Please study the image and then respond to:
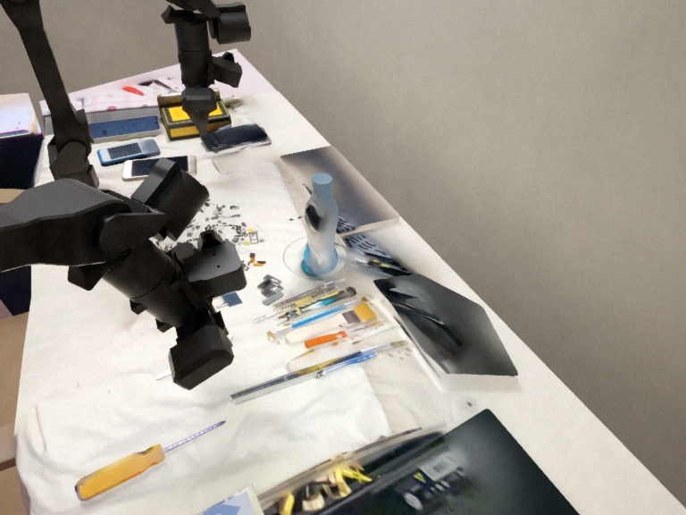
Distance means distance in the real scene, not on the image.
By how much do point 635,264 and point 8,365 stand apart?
1.192 meters

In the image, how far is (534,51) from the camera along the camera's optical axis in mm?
796

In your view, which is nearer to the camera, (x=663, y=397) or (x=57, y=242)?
(x=57, y=242)

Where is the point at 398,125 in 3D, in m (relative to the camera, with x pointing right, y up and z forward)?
(0.135, 0.317, 1.205)

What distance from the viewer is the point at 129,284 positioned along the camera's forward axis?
0.477 meters

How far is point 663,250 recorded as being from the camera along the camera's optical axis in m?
0.703

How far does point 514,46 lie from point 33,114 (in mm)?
1109

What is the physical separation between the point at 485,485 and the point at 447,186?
67.0cm

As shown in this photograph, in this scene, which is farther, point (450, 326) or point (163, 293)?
point (450, 326)

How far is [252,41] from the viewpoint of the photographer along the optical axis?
194.5cm

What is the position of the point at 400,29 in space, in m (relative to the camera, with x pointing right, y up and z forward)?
(0.125, 0.495, 1.089)

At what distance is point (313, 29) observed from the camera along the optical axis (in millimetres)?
1452

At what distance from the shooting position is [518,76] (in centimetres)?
84.0

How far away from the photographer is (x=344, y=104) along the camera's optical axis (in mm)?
1421

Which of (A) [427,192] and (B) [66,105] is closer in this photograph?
(B) [66,105]

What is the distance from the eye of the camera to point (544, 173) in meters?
0.852

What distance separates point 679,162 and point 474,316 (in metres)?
0.335

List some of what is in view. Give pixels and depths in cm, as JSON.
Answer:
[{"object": "black angular sheet", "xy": [448, 332], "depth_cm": 72.6}, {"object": "blue liquid bottle", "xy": [326, 213], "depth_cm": 76.5}, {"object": "black phone", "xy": [251, 133], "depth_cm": 116.5}, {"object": "large yellow screwdriver", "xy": [145, 460], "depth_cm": 58.9}, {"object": "blue white phone", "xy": [105, 160], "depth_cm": 106.5}]
